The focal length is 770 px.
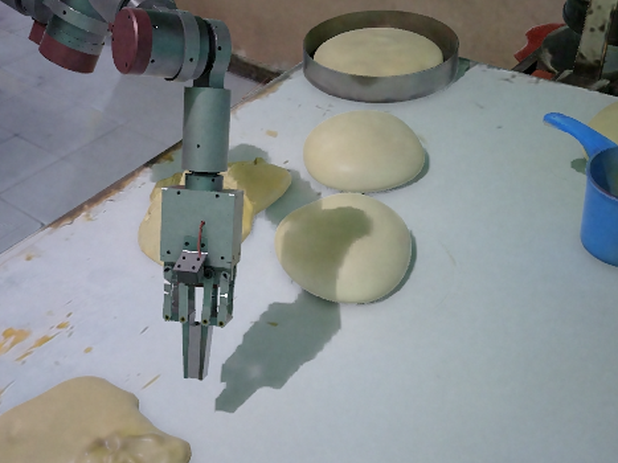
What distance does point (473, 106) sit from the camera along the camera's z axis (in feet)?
4.767

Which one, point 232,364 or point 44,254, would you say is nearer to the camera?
point 232,364

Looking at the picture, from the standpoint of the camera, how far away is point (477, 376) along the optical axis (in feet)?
3.088

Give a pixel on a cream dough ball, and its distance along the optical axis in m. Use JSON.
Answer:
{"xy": [381, 146], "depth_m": 1.245}

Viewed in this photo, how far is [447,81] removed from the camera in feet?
4.954

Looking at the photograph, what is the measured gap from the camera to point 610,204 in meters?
1.025

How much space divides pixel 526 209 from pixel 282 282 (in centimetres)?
40.5

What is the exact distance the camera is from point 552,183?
1251mm

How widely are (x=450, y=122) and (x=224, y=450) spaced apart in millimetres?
789

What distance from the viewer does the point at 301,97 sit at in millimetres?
1507

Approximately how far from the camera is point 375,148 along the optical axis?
124.1 cm

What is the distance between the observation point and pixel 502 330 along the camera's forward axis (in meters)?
1.000

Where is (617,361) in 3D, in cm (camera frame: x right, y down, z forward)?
(37.9, 16.0, 95.2)

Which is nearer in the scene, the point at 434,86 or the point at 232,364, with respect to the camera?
the point at 232,364

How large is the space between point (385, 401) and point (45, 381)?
0.425 meters

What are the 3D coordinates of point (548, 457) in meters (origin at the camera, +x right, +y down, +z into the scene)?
(0.263, 0.248, 0.849)

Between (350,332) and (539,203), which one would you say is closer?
(350,332)

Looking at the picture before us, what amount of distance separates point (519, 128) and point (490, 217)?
0.275 metres
